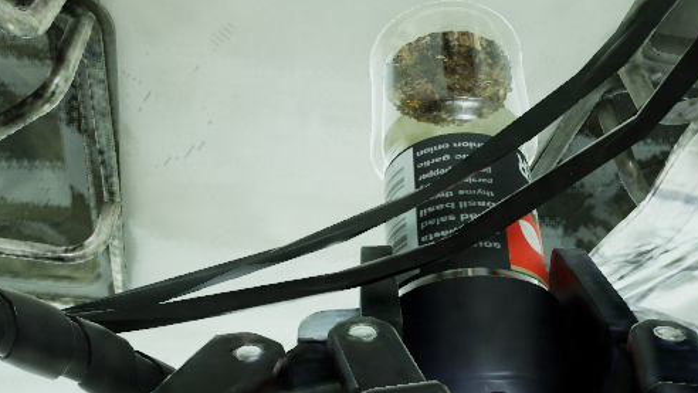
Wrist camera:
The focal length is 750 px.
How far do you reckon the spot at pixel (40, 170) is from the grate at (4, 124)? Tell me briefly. About 0.123 m.
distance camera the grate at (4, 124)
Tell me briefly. 0.236 m from the camera.
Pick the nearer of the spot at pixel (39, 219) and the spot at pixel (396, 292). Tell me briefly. The spot at pixel (396, 292).
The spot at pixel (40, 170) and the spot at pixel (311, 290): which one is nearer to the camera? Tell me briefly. The spot at pixel (311, 290) is in front.
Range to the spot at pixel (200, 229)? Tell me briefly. About 0.350 m from the camera.
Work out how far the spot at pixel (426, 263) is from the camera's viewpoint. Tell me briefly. 0.140 m.
